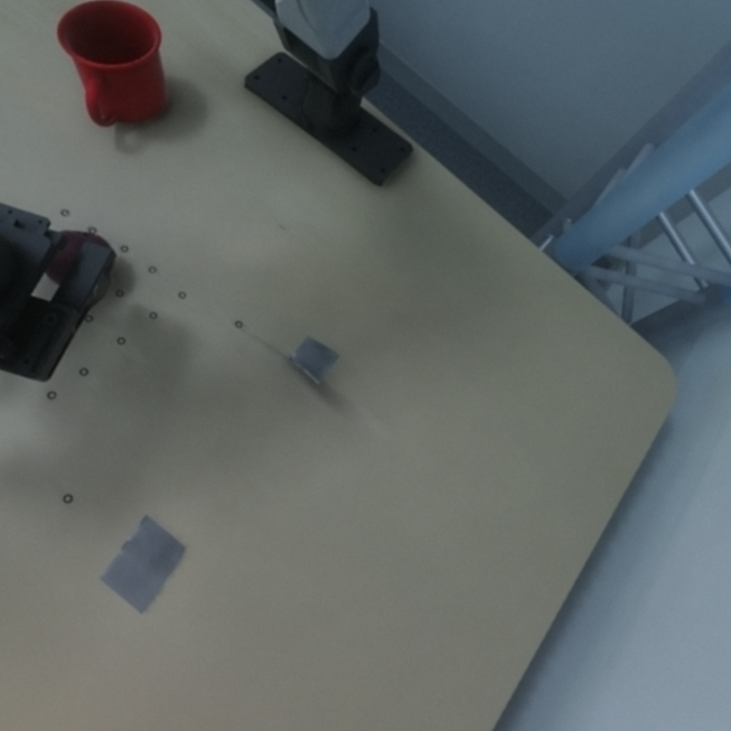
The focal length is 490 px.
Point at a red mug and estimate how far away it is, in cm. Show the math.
Location: (119, 40)
Edge pixels: (79, 76), (160, 43)
Size in the image = sqrt((160 - 79)^2 + (76 - 43)^2) = 87 px
True size ≈ 8.4 cm
Distance from the camera = focal length * true size / size in the image = 490 * 8.4 / 87 = 47.3 cm
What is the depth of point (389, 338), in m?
0.479
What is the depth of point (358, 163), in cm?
53.7
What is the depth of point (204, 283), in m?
0.461
